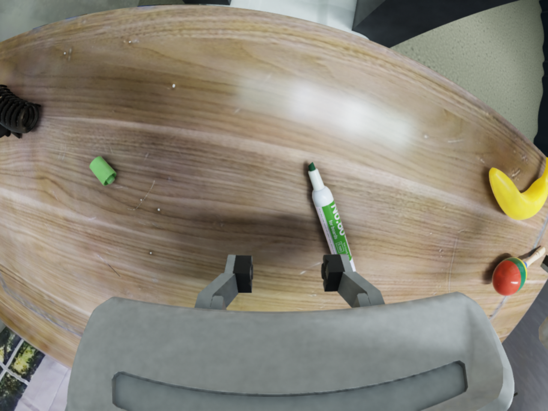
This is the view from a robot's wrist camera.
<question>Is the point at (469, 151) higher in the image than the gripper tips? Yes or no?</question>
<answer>Yes.</answer>
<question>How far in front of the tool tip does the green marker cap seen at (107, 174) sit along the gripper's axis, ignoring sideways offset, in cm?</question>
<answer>5.9 cm.</answer>
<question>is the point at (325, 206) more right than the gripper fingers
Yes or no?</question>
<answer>Yes.</answer>
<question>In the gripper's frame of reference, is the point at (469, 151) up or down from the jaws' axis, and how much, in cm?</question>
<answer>Up 5.6 cm.</answer>
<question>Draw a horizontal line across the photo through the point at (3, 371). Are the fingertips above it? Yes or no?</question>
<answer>Yes.</answer>
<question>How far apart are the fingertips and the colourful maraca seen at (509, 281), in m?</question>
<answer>0.332 m.</answer>
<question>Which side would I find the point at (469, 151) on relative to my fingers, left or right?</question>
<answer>Right.</answer>
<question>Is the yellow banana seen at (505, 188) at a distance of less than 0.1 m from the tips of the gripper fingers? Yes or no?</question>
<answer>No.</answer>
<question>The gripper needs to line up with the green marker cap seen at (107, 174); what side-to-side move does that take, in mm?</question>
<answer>Left 158 mm.</answer>
